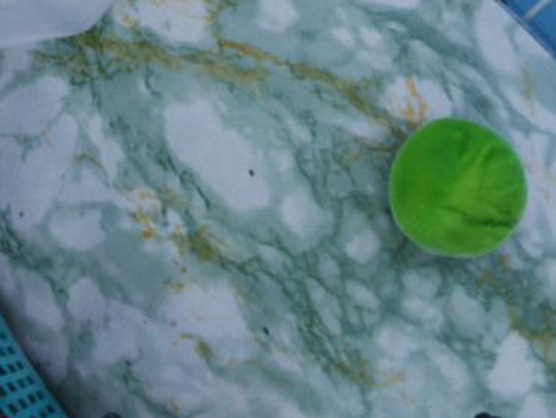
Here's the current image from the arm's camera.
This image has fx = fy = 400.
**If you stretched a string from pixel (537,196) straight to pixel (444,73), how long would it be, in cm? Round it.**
11

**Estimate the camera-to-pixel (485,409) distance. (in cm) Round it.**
22

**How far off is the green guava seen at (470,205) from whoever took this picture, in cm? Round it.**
17

